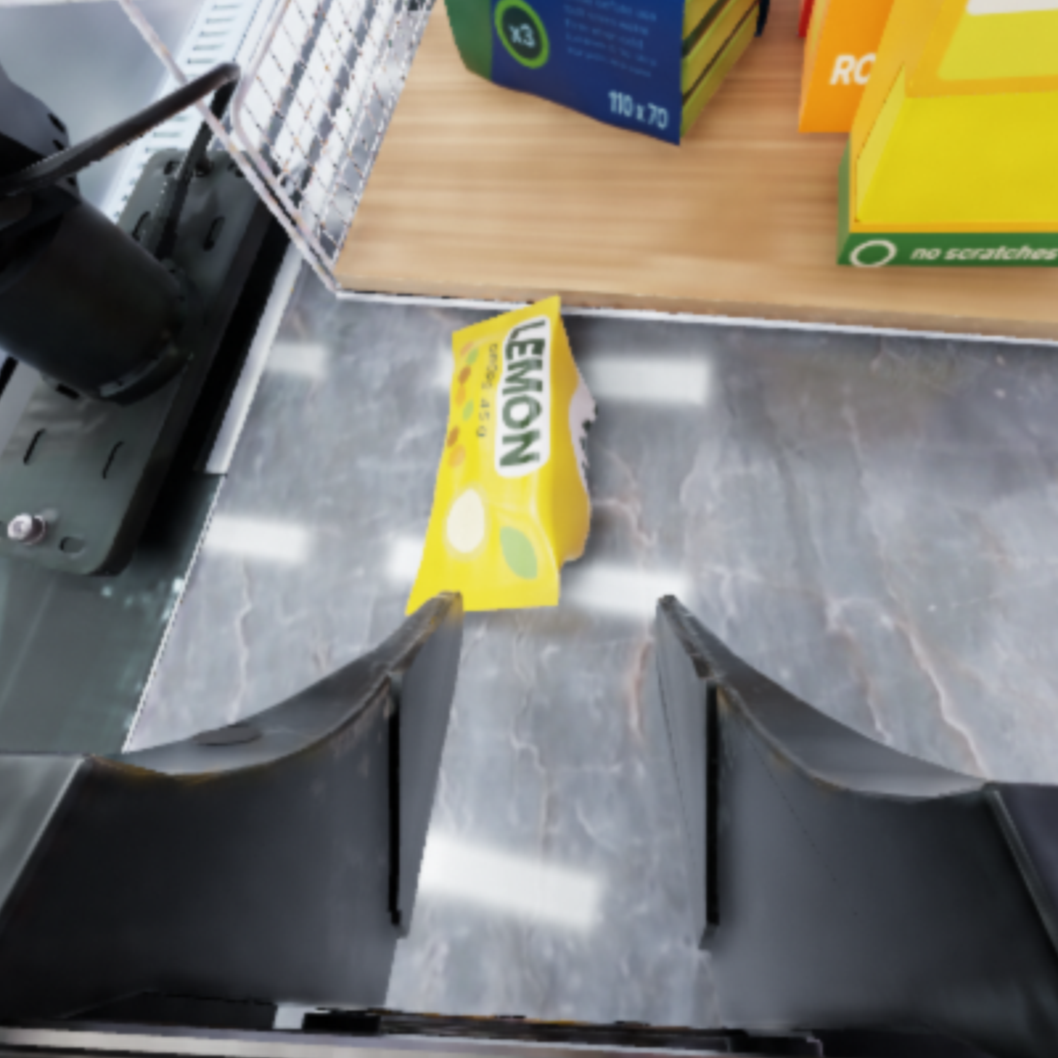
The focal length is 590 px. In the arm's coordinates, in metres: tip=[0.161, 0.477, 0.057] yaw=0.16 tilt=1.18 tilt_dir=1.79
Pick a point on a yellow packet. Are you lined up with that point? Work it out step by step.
Yellow packet: pixel (511, 398)
Spot straight below the gripper: (592, 622)
Error right in the image ≈ -0.025 m
Error up in the image ≈ 0.073 m
Image right, in the arm's axes = (cos(yaw), sin(yaw)) = (cos(0.16), sin(0.16)) = (0.987, 0.159)
Image up, in the arm's axes = (-sin(yaw), cos(yaw)) = (-0.159, 0.987)
Move = error right × image right + error up × image up = -0.025 × (0.987, 0.159) + 0.073 × (-0.159, 0.987) = (-0.036, 0.068) m
New position = tip + move = (0.161, 0.477) + (-0.036, 0.068) = (0.125, 0.545) m
Distance to move = √((-0.036)² + 0.068²) = 0.077 m
Lined up (within 0.02 m)? 0.077 ≥ 0.02, so no
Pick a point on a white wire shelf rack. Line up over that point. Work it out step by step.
White wire shelf rack: pixel (718, 247)
Spot straight below the gripper: (592, 622)
Error right in the image ≈ 0.050 m
Error up in the image ≈ 0.144 m
Image right, in the arm's axes = (cos(yaw), sin(yaw)) = (cos(0.16), sin(0.16)) = (0.987, 0.159)
Image up, in the arm's axes = (-sin(yaw), cos(yaw)) = (-0.159, 0.987)
Move = error right × image right + error up × image up = 0.050 × (0.987, 0.159) + 0.144 × (-0.159, 0.987) = (0.026, 0.150) m
New position = tip + move = (0.161, 0.477) + (0.026, 0.150) = (0.187, 0.627) m
Distance to move = √(0.026² + 0.150²) = 0.152 m
Already lined up (within 0.02 m)? 0.152 ≥ 0.02, so no
